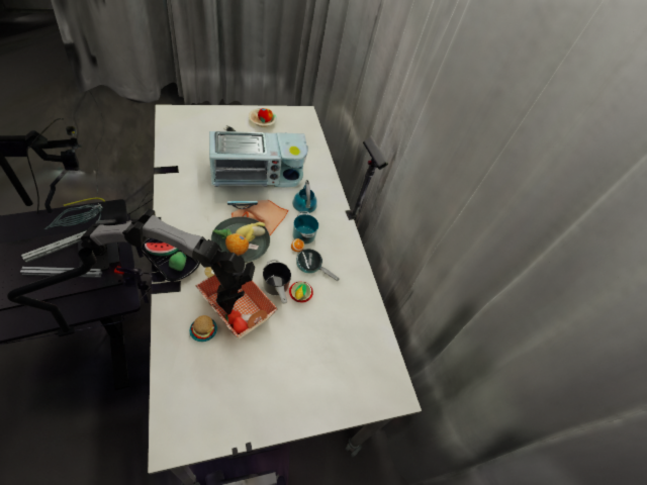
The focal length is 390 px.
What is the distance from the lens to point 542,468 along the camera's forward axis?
3.613 feet

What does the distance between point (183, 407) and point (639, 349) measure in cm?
124.5

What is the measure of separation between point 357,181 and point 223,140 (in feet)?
3.16

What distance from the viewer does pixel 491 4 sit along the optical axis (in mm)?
1042

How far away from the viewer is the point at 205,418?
127.8 centimetres

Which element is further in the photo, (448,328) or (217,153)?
(217,153)

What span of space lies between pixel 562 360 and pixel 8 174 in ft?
6.52

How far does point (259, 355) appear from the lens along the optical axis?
1.43 m

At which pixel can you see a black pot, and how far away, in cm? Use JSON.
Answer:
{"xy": [271, 278], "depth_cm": 163.7}

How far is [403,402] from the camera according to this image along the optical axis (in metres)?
1.42

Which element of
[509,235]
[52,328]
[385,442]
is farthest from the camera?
[385,442]

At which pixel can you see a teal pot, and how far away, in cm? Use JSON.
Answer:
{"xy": [302, 228], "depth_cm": 182.8}

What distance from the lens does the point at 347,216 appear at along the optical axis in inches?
75.70

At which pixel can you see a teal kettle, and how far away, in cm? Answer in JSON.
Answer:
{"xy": [304, 201], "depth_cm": 184.9}

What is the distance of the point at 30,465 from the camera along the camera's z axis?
176.1 cm

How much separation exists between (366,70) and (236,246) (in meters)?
1.36

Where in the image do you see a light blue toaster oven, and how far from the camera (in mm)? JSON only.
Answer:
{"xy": [279, 168], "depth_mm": 1844}

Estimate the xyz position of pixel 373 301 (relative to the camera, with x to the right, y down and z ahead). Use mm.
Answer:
(212, 250, 1655)

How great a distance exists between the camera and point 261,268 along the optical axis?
1.66 m

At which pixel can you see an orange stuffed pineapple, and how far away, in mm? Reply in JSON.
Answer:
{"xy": [238, 247], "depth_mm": 1616}

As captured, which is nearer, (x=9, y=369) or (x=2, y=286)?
(x=2, y=286)

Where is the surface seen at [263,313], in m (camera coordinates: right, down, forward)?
(-0.217, 0.257, 1.412)
